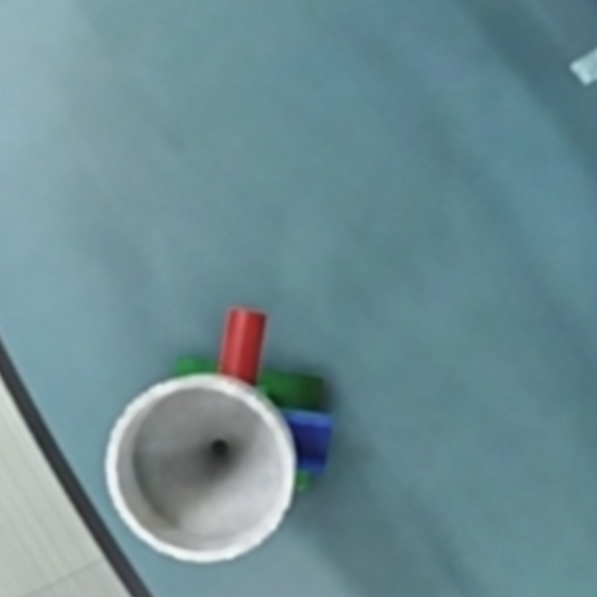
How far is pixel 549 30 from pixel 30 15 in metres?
0.257

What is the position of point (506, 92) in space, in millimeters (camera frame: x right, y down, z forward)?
(96, -93, 259)

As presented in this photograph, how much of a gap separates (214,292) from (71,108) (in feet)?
0.363

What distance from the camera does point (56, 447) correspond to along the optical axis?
248mm

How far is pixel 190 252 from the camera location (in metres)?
0.255

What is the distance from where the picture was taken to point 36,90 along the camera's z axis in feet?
0.860

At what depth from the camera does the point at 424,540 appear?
0.798 feet

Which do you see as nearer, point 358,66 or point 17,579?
point 358,66

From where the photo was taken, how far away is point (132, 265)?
25.4 cm

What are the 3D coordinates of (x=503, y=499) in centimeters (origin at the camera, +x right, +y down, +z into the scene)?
(8.8, 8.5, 24.4)

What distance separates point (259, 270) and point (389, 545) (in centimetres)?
12.8

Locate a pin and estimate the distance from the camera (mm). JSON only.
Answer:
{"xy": [238, 339], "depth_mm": 205}

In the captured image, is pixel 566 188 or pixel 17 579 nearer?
pixel 566 188

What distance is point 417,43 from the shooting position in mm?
262

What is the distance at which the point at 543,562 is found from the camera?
241 mm

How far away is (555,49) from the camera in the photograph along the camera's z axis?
26.1 centimetres

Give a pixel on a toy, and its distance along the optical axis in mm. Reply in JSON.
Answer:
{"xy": [172, 454], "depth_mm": 168}

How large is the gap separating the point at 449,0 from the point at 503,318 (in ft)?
0.493
